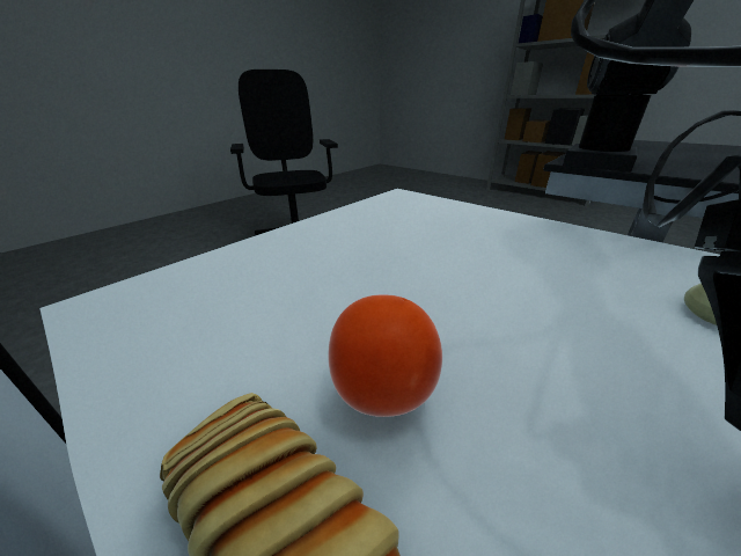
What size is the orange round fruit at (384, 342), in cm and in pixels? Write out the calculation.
Physical size ≈ 7.3 cm
Edges: (384, 294), (384, 416)
Size in pixels = 416 − 294 = 122 px
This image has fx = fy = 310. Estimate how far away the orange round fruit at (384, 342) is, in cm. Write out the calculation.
Depth = focal length × physical size / size in pixels = 310 × 7.3 / 122 = 18.5 cm
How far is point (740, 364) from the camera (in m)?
0.135
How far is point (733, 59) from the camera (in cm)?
7.5
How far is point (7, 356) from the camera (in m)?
0.562
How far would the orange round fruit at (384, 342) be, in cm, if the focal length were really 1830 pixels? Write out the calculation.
Depth = focal length × physical size / size in pixels = 1830 × 7.3 / 122 = 109.5 cm
